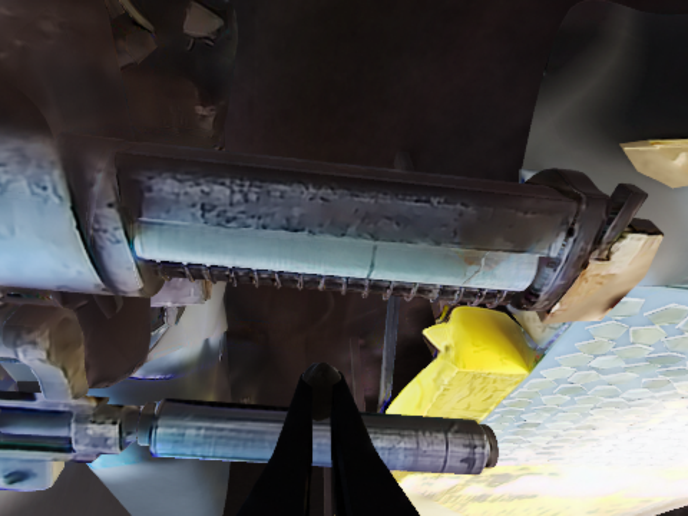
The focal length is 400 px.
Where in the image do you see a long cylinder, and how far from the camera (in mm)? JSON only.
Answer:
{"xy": [258, 439], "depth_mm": 276}

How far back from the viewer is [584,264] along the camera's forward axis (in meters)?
0.243

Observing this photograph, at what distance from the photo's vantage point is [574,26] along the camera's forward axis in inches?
29.16

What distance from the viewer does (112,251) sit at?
0.208m

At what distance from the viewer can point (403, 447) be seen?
11.37 inches

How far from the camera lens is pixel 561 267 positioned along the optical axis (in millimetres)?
242

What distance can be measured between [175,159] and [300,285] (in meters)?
0.106

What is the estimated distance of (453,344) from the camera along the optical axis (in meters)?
0.737

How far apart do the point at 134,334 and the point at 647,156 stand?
27.32 inches

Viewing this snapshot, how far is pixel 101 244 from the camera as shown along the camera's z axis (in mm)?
205

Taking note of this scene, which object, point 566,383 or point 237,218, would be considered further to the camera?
point 566,383

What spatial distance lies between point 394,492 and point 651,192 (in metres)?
0.632

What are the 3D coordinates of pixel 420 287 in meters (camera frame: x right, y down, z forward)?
(0.050, 0.019, 0.270)

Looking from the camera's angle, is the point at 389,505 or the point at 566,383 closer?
the point at 389,505

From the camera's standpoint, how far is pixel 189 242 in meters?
0.220

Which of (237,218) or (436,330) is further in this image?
(436,330)

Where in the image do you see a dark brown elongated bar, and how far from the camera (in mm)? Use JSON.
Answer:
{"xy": [225, 187], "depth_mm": 205}

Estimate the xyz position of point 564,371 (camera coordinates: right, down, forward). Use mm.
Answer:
(371, 194, 714)

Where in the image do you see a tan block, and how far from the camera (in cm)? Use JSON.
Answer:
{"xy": [644, 242], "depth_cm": 23.7}

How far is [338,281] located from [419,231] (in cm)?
6.5
